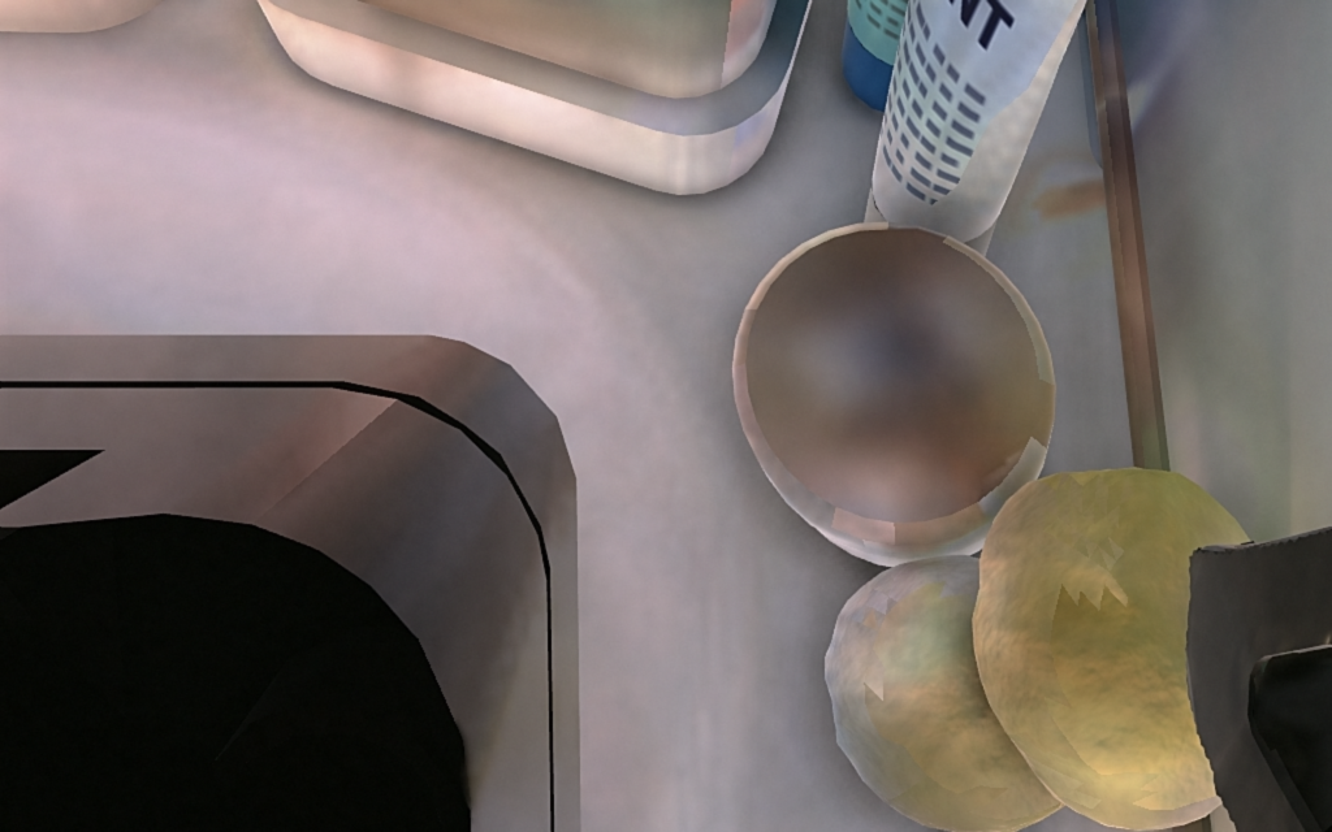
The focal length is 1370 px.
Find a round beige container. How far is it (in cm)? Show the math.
Position in the image: (882, 429)
Edge pixels: (796, 512), (990, 262)
Size in the image = √((990 − 796)² + (512 − 262)²) = 316 px
Real size ≈ 6.1 cm
Depth = focal length × real size / size in the image = 1370 × 6.1 / 316 = 26.4 cm
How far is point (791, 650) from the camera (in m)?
0.284
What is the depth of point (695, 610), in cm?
29.4
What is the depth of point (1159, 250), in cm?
27.7
